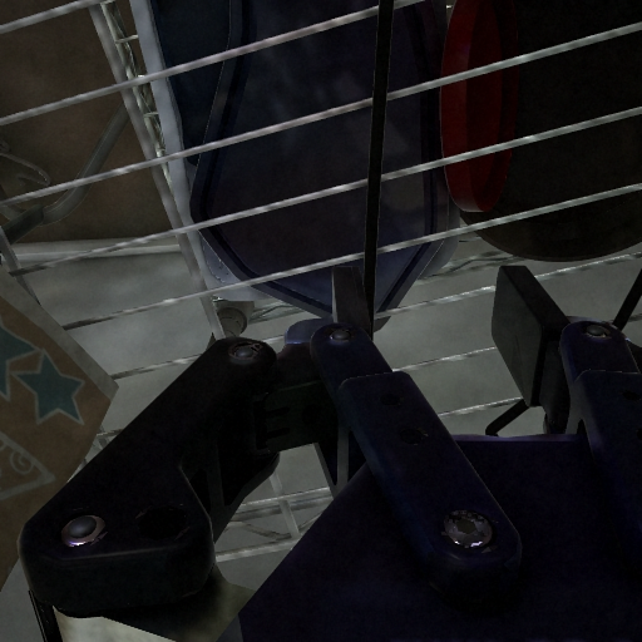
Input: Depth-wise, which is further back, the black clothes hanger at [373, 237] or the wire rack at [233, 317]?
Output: The wire rack.
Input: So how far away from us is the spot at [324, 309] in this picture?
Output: 18.8 in.
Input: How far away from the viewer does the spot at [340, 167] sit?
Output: 16.6 in.
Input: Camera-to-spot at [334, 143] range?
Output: 16.4 in.
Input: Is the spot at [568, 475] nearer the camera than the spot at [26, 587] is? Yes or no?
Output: Yes.
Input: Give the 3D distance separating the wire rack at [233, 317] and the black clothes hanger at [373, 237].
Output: 14.0 in.
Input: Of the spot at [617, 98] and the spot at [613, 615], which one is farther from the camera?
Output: The spot at [617, 98].
